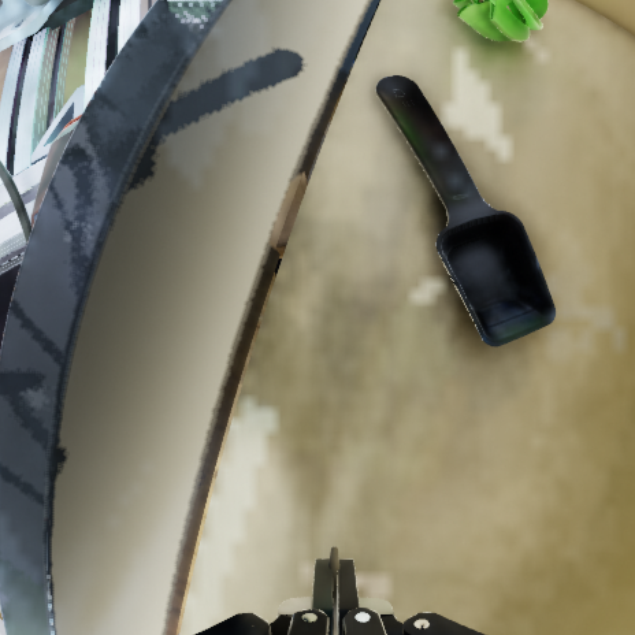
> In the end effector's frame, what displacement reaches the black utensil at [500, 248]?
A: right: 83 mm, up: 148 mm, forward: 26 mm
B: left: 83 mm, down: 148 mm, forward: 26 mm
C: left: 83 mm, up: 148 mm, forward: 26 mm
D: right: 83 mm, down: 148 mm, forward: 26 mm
A
